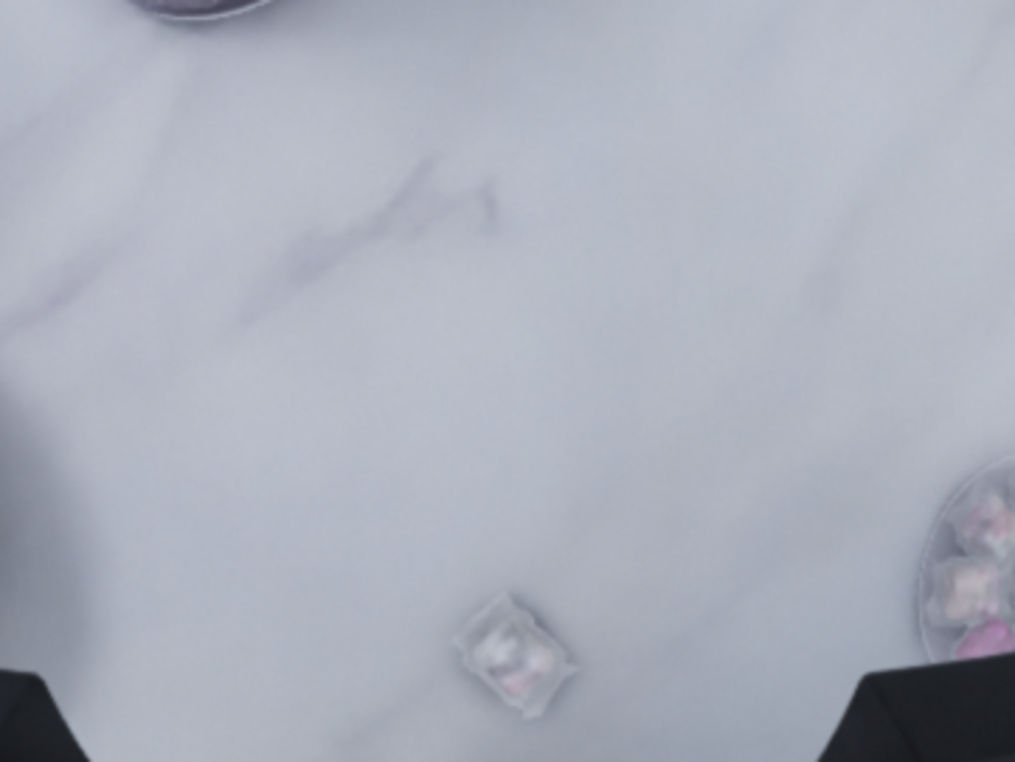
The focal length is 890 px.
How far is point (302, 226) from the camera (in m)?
0.205
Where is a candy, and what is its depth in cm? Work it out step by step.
Position in the image: (504, 628)
Edge pixels: (473, 615), (553, 695)
Apparent span = √((553 - 473)² + (695 - 615)²) = 113 px
True span ≈ 2.5 cm
Depth = focal length · true span / apparent span = 890 · 2.5 / 113 = 19.7 cm
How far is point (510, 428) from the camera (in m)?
0.197
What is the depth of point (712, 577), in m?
0.191
